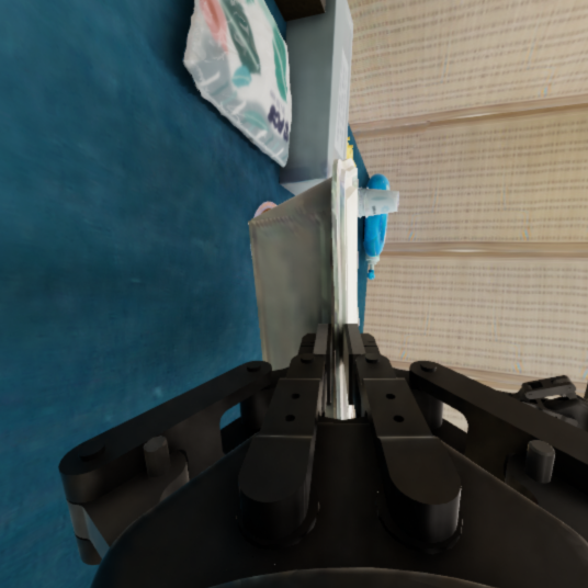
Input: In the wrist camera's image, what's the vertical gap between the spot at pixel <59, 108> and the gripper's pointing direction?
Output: 11.4 cm up.
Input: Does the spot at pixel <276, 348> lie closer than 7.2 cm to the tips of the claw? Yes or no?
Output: Yes.
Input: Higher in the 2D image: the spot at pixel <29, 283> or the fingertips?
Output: The spot at pixel <29, 283>.
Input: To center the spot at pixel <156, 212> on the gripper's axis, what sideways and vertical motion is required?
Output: 12.3 cm left / 6.3 cm up.
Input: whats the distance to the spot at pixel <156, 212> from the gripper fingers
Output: 15.7 cm.
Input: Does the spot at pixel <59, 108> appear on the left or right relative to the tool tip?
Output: Left.
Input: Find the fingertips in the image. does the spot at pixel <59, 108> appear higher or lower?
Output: Higher.
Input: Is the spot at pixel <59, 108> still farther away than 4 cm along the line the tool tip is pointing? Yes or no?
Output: No.
